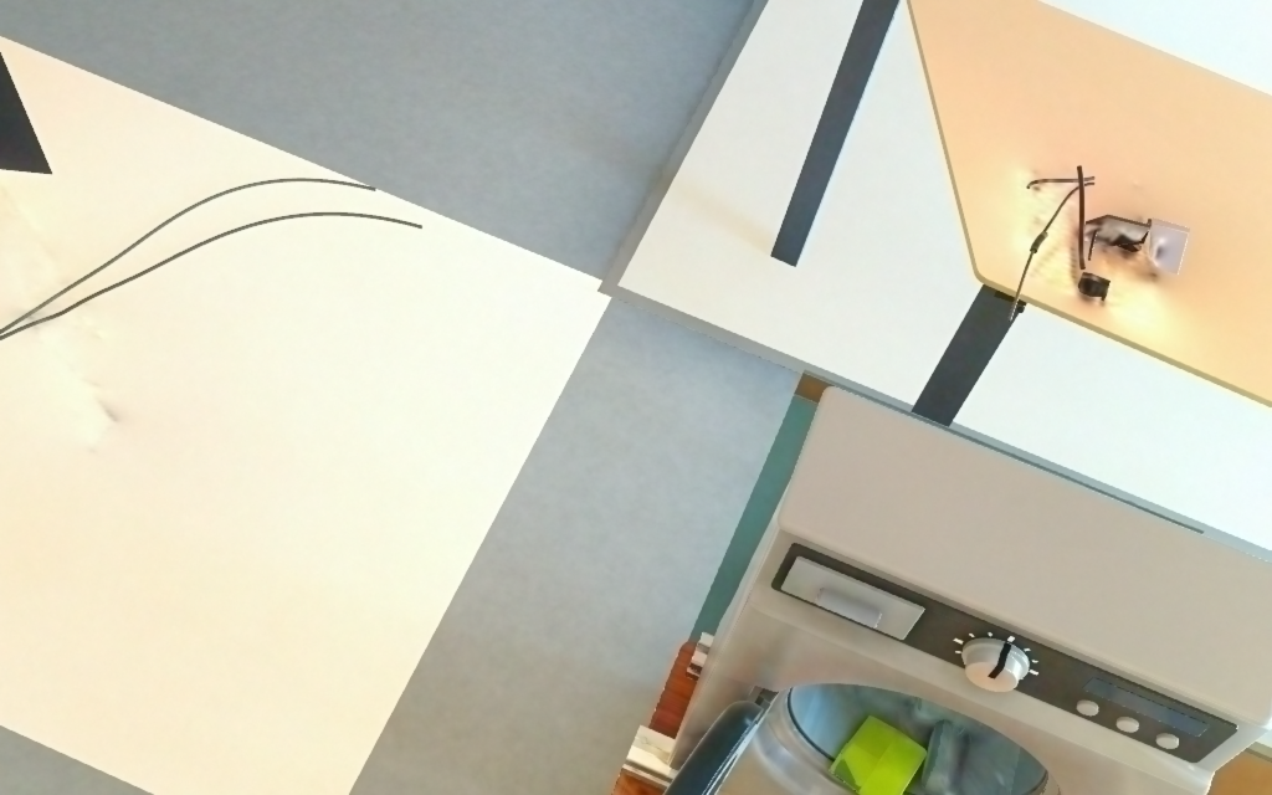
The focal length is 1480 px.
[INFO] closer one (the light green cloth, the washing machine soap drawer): The washing machine soap drawer
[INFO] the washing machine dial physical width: 5 cm
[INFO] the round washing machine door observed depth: 112 cm
